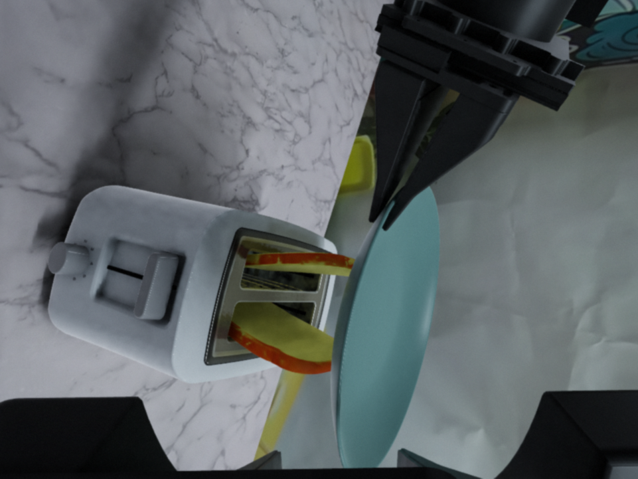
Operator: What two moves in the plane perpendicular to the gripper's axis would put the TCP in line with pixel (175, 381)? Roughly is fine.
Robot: You'd move 8 inches left and 7 inches down.
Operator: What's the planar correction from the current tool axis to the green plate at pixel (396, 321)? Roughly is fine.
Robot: Right: 2 inches, down: 1 inch.
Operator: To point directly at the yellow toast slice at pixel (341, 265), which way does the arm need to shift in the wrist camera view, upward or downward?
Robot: Up.
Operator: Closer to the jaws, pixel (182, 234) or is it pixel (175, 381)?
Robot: Pixel (182, 234).
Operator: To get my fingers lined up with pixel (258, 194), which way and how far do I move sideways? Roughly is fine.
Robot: Left: 5 inches.
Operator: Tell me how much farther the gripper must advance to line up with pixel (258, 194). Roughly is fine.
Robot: About 17 inches.
